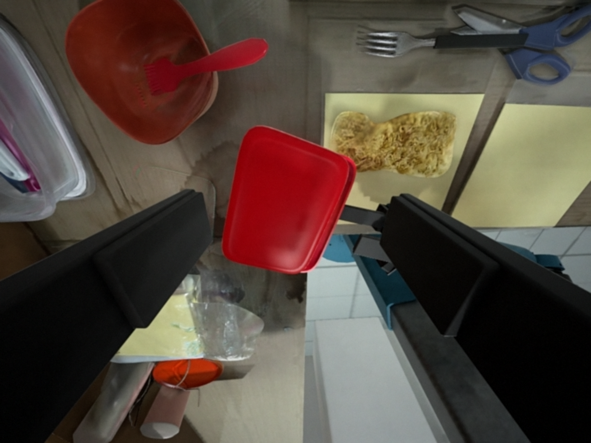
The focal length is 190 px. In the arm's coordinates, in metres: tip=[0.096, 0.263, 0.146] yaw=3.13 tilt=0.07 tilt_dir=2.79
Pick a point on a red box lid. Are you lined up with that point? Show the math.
Red box lid: pixel (299, 180)
Spot straight below the gripper: (289, 161)
Offset right in the image: about 0.010 m
Offset up in the image: about -0.020 m
Image right, in the arm's axes = (cos(yaw), sin(yaw)) = (cos(3.13), sin(3.13)) = (-1.000, 0.012)
Image up, in the arm's axes = (-sin(yaw), cos(yaw)) = (-0.012, -1.000)
Move = offset right * image right + offset up * image up = 0.010 * (-1.000, 0.012) + (-0.020) * (-0.012, -1.000) = (-0.010, 0.020) m
New position = tip + move = (0.096, 0.263) + (-0.010, 0.020) = (0.086, 0.283) m
Length of the move = sqrt((-0.010)^2 + 0.020^2) = 0.022 m
Lined up (within 0.02 m)? 0.022 >= 0.02, so no
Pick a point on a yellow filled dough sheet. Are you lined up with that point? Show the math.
Yellow filled dough sheet: pixel (375, 104)
Spot straight below the gripper: (289, 161)
Offset right in the image: about 0.125 m
Offset up in the image: about 0.057 m
Image right, in the arm's axes = (cos(yaw), sin(yaw)) = (cos(3.13), sin(3.13)) = (-1.000, 0.012)
Image up, in the arm's axes = (-sin(yaw), cos(yaw)) = (-0.012, -1.000)
Move = offset right * image right + offset up * image up = 0.125 * (-1.000, 0.012) + 0.057 * (-0.012, -1.000) = (-0.126, -0.056) m
New position = tip + move = (0.096, 0.263) + (-0.126, -0.056) = (-0.030, 0.207) m
Length of the move = sqrt((-0.126)^2 + (-0.056)^2) = 0.138 m
Lined up (within 0.02 m)? 0.138 >= 0.02, so no
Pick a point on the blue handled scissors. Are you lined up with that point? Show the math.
Blue handled scissors: pixel (543, 37)
Spot straight below the gripper: (289, 161)
Offset right in the image: about 0.323 m
Offset up in the image: about 0.134 m
Image right, in the arm's axes = (cos(yaw), sin(yaw)) = (cos(3.13), sin(3.13)) = (-1.000, 0.012)
Image up, in the arm's axes = (-sin(yaw), cos(yaw)) = (-0.012, -1.000)
Move = offset right * image right + offset up * image up = 0.323 * (-1.000, 0.012) + 0.134 * (-0.012, -1.000) = (-0.325, -0.130) m
New position = tip + move = (0.096, 0.263) + (-0.325, -0.130) = (-0.229, 0.133) m
Length of the move = sqrt((-0.325)^2 + (-0.130)^2) = 0.350 m
Lined up (within 0.02 m)? 0.350 >= 0.02, so no
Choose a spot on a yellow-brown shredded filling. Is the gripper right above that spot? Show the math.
Yellow-brown shredded filling: pixel (369, 144)
Spot straight below the gripper: (289, 161)
Offset right in the image: about 0.124 m
Offset up in the image: about 0.005 m
Image right, in the arm's axes = (cos(yaw), sin(yaw)) = (cos(3.13), sin(3.13)) = (-1.000, 0.012)
Image up, in the arm's axes = (-sin(yaw), cos(yaw)) = (-0.012, -1.000)
Move = offset right * image right + offset up * image up = 0.124 * (-1.000, 0.012) + 0.005 * (-0.012, -1.000) = (-0.124, -0.004) m
New position = tip + move = (0.096, 0.263) + (-0.124, -0.004) = (-0.028, 0.259) m
Length of the move = sqrt((-0.124)^2 + (-0.004)^2) = 0.124 m
Lined up (within 0.02 m)? 0.124 >= 0.02, so no
